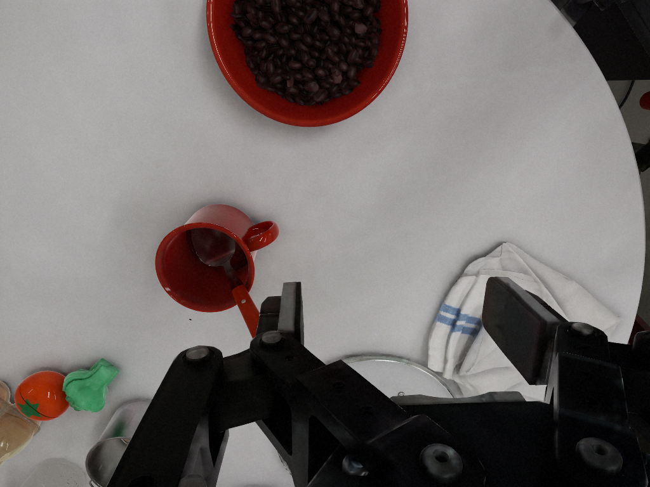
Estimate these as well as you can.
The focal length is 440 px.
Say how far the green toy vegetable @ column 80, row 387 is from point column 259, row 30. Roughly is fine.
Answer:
17in
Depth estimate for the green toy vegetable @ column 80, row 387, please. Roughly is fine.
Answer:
20in
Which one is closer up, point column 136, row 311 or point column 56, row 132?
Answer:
Point column 56, row 132
